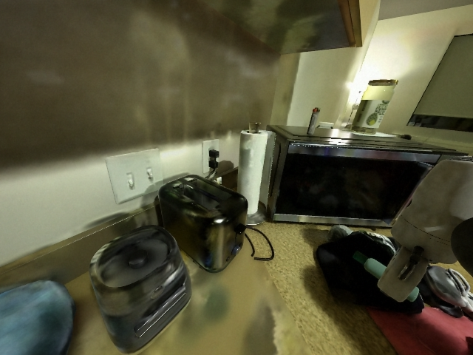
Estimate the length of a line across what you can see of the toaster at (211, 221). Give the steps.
Real size: about 26.2 cm
Endpoints: (167, 182), (241, 248)
Size in the image = sqrt((241 - 167)^2 + (248 - 182)^2) = 99 px
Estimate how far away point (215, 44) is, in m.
0.449
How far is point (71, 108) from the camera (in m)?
0.271
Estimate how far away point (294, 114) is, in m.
1.121
